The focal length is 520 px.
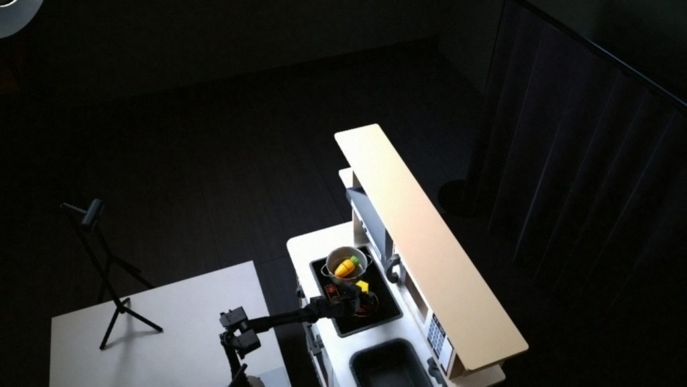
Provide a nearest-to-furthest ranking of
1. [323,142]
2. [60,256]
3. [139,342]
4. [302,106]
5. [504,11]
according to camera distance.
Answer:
[139,342], [504,11], [60,256], [323,142], [302,106]

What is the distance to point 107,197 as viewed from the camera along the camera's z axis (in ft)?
8.56

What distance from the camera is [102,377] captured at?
58.48 inches

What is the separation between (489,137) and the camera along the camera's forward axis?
2.25 meters

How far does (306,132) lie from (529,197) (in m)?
1.32

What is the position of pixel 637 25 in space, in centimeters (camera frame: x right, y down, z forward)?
(113.5, -65.0, 202.8)

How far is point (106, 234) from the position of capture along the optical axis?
7.995 feet

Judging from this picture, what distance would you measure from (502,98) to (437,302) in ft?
4.00

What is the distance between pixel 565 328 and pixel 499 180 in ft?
2.18

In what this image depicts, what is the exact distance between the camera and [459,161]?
2772mm

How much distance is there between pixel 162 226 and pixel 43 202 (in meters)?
0.65

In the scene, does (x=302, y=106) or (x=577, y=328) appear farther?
(x=302, y=106)

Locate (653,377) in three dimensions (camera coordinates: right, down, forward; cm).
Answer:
(98.6, 58.4, 167.1)

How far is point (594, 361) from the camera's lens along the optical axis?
1.95m

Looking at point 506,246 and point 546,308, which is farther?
point 506,246

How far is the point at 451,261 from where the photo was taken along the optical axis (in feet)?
3.63

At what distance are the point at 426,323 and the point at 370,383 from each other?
1.282 ft

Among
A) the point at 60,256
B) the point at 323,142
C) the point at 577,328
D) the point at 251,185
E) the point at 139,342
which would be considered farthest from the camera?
the point at 323,142

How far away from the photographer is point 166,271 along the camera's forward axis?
2.28 m

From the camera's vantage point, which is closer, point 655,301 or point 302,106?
point 655,301

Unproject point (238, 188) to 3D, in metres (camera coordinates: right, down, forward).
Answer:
(-0.530, -0.025, 2.647)

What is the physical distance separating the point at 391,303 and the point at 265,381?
0.41 meters

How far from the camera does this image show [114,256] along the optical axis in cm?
180.4
